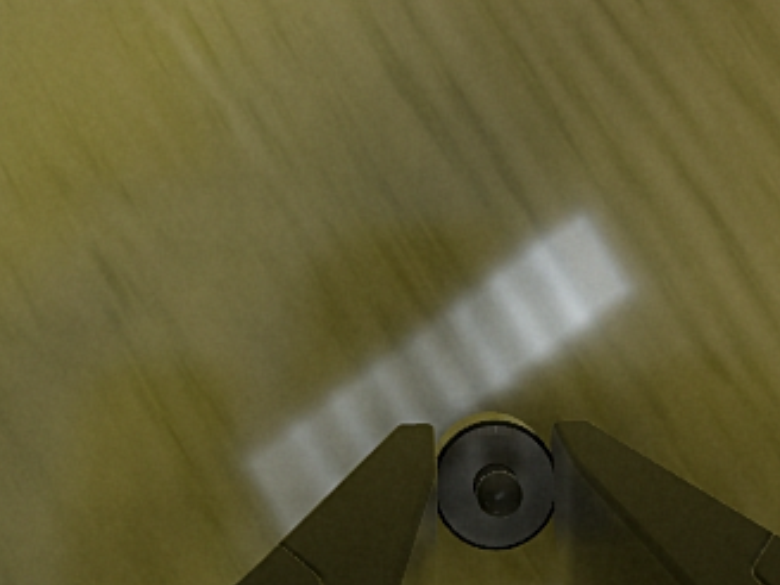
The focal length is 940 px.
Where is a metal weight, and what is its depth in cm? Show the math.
Position in the image: (493, 462)
Edge pixels: (494, 411), (494, 551)
Size in pixels = 551 - 411 = 140 px
Actual size ≈ 1.5 cm
Depth = focal length · actual size / size in pixels = 940 · 1.5 / 140 = 10.1 cm
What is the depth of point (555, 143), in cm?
14.3
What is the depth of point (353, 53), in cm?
14.3
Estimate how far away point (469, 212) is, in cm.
14.2
